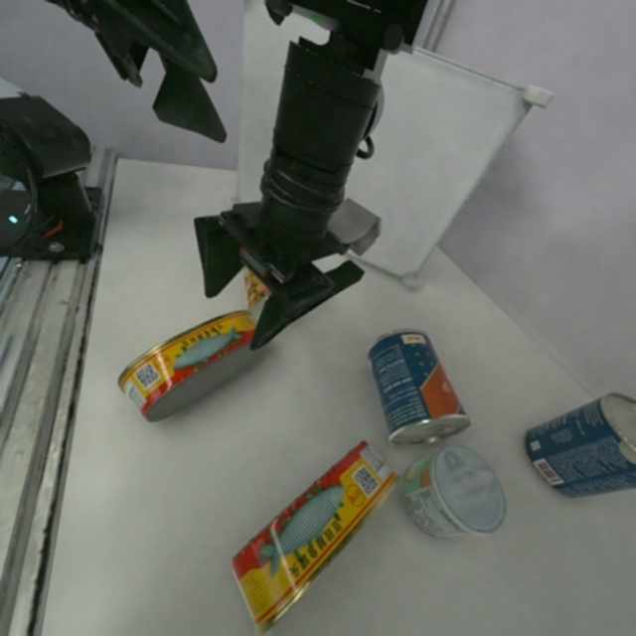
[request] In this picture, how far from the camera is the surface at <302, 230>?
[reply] 0.198 m
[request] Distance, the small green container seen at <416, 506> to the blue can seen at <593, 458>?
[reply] 0.200 m
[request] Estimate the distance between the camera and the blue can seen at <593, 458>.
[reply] 0.279 m
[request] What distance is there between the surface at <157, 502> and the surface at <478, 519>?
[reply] 0.268 m
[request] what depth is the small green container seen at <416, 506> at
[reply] 0.253 m
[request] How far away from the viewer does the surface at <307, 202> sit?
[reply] 0.181 m
